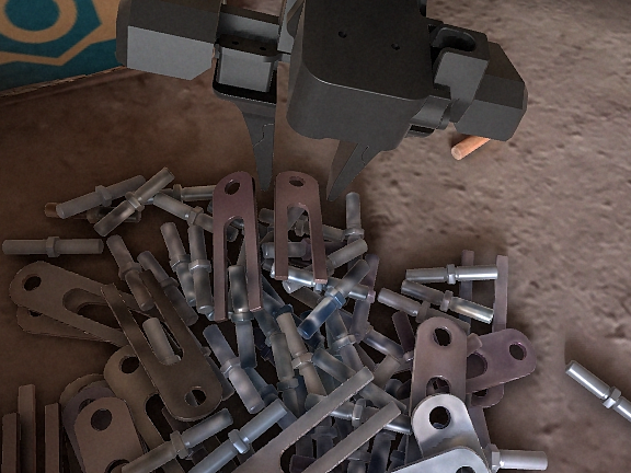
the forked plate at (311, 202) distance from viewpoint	32.3 cm.
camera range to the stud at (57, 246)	31.6 cm.
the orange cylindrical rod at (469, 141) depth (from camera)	35.4 cm.
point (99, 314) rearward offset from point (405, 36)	10.0 cm.
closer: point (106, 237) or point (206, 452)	Point (206, 452).
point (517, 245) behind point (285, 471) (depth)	5.8 cm.
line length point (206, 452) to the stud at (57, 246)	13.9 cm.
